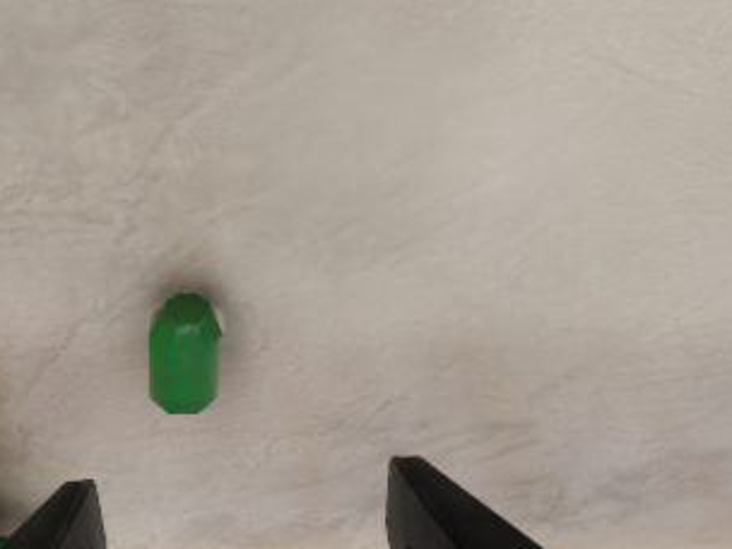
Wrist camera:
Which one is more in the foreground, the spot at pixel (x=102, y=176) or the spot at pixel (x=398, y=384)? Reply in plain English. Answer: Going with the spot at pixel (x=102, y=176).
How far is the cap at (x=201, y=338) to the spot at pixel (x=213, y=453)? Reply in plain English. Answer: Roughly 70 mm.
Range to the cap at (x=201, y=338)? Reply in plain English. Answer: It's about 139 mm away.
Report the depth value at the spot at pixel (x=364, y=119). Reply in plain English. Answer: The camera is 131 mm from the spot at pixel (x=364, y=119).
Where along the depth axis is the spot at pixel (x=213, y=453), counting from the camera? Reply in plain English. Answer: Depth: 194 mm.
